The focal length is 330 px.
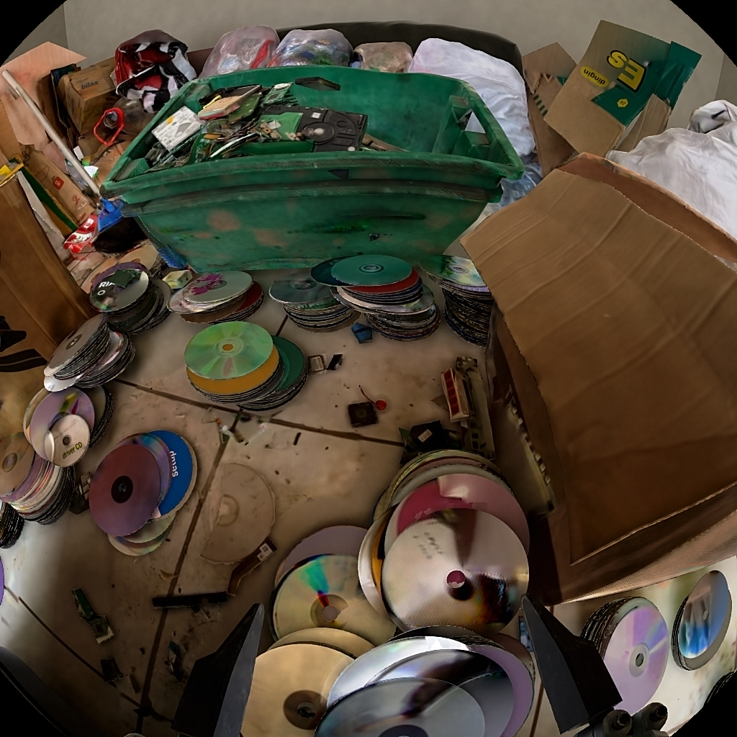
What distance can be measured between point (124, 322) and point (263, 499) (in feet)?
1.335

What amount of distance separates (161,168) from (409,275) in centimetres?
37.8

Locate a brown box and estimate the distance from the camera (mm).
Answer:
(605,103), 362 mm

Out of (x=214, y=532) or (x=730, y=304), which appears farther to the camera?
(x=214, y=532)

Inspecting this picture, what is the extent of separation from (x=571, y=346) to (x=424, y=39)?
106.6 cm

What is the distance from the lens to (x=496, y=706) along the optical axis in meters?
0.131

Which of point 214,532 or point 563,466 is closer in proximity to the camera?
point 563,466

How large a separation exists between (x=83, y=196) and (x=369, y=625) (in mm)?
1272

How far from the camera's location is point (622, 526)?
9.4cm

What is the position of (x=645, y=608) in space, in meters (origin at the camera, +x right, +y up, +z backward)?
(0.276, -0.239, -0.178)

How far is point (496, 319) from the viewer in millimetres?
391

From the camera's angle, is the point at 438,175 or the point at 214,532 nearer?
the point at 214,532

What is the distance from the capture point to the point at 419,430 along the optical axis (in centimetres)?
37.5

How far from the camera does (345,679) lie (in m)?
0.146

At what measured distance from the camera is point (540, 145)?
2.068 ft

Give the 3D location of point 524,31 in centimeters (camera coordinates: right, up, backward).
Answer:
(55.4, 119.9, -62.1)

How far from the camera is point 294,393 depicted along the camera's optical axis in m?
0.408

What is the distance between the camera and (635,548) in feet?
0.422
